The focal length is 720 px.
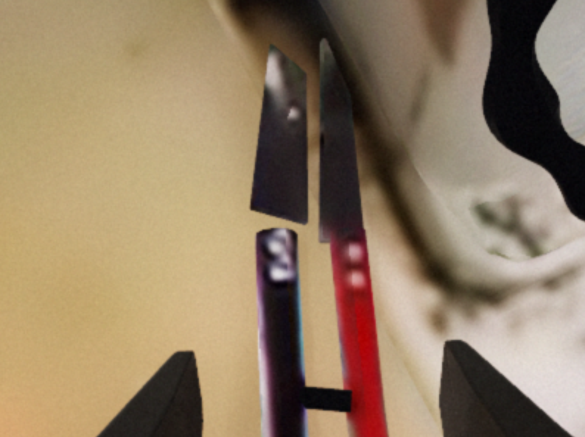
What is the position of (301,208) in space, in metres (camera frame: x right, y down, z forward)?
(0.002, -0.002, 0.145)

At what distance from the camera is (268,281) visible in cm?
13.5

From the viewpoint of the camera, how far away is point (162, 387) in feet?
0.317

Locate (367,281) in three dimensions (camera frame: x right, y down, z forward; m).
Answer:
(0.014, 0.012, 0.137)

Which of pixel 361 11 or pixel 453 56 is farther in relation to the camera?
pixel 361 11

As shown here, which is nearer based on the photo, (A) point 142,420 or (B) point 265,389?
(A) point 142,420

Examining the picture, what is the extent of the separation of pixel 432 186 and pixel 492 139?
0.026 m

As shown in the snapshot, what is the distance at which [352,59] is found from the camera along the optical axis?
166 mm

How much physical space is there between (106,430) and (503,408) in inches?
1.85

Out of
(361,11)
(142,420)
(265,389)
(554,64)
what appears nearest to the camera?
(142,420)

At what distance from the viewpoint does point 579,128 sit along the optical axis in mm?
138

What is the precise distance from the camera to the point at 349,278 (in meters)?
0.136

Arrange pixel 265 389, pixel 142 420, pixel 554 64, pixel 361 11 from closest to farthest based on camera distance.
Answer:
1. pixel 142 420
2. pixel 554 64
3. pixel 265 389
4. pixel 361 11

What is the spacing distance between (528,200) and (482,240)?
0.041 ft

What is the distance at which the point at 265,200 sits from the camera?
14.3cm

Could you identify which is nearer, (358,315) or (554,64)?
(554,64)

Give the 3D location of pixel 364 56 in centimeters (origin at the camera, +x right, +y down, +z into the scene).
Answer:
(1.6, -3.6, 15.9)

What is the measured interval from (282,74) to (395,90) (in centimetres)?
2.4

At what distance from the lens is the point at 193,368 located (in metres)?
0.110

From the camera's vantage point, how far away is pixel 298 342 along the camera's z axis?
0.132 m

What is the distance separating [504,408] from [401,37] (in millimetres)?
76

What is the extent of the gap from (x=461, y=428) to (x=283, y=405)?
37mm

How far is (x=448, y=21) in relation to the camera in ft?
0.374
